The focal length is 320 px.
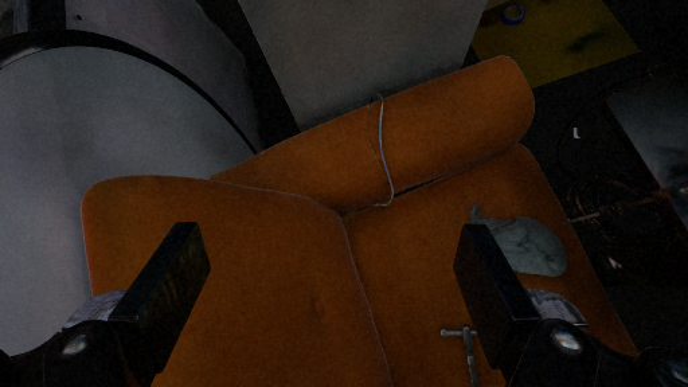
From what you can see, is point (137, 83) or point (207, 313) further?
point (137, 83)

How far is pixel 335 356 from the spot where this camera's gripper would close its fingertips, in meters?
0.485

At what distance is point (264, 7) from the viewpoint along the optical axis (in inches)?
19.34

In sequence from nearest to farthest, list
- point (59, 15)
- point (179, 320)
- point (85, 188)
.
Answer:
1. point (179, 320)
2. point (85, 188)
3. point (59, 15)

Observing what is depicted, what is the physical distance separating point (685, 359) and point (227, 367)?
44.2 cm

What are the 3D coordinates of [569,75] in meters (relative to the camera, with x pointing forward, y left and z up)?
(1.337, -0.928, 0.485)

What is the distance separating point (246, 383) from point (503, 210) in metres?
0.651

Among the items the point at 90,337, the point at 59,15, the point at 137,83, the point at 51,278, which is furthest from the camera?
the point at 137,83

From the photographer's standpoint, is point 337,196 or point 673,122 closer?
point 673,122

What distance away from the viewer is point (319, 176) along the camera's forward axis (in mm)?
721

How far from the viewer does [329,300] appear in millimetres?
585

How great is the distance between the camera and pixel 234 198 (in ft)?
1.763

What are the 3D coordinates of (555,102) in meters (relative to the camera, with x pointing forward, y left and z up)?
(1.310, -0.855, 0.366)

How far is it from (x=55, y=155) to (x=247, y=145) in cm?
69.2

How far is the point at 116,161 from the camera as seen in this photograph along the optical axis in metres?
0.550

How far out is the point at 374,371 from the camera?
0.606 meters

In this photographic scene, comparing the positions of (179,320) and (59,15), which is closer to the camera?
(179,320)

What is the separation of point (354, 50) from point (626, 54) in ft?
4.498

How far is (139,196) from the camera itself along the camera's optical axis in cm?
43.6

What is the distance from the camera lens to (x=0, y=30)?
48.6 centimetres

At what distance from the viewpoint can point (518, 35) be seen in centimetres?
141.0

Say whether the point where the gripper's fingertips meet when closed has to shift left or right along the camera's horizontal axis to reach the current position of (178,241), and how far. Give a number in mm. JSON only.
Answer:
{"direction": "left", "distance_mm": 44}

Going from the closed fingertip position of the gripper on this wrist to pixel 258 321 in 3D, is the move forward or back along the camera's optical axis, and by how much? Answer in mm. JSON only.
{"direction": "forward", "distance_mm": 334}

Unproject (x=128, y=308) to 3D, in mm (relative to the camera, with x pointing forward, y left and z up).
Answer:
(75, 50, -27)

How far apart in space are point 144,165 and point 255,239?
0.290 m

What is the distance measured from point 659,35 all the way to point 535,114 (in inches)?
25.40

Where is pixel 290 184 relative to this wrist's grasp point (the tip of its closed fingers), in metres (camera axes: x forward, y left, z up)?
(0.602, 0.114, 0.030)
